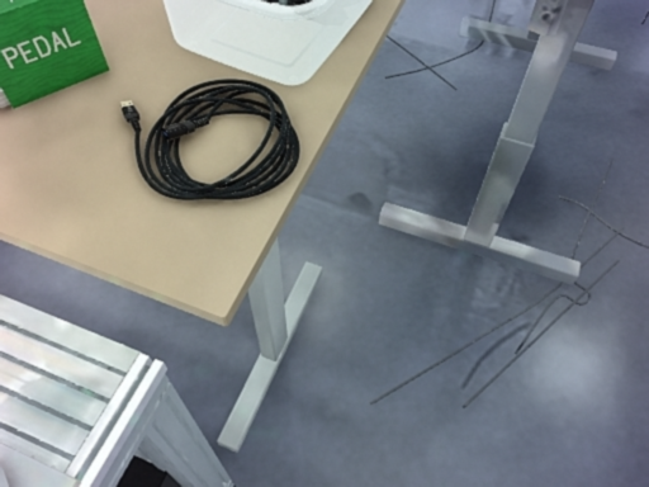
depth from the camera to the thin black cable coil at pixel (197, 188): 53 centimeters
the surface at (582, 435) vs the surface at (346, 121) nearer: the surface at (582, 435)
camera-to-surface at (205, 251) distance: 51 centimeters
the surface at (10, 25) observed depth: 54 centimeters
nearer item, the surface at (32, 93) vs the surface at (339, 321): the surface at (32, 93)
